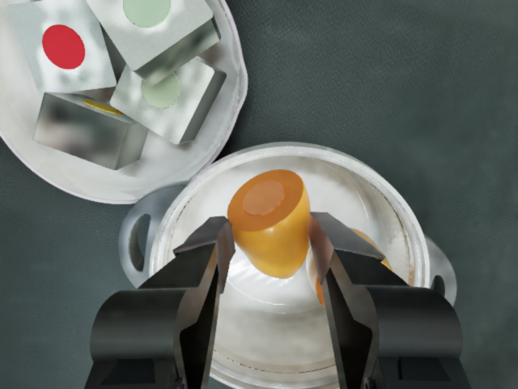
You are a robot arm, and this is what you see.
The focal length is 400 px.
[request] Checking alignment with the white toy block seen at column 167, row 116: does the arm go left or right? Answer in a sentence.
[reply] In the photo, the white toy block seen at column 167, row 116 is found to the left of the gripper.
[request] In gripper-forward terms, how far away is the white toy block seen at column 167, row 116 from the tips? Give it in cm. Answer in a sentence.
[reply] Projected onto the approach axis, the distance from the fingertips to the white toy block seen at column 167, row 116 comes to 2.9 cm.
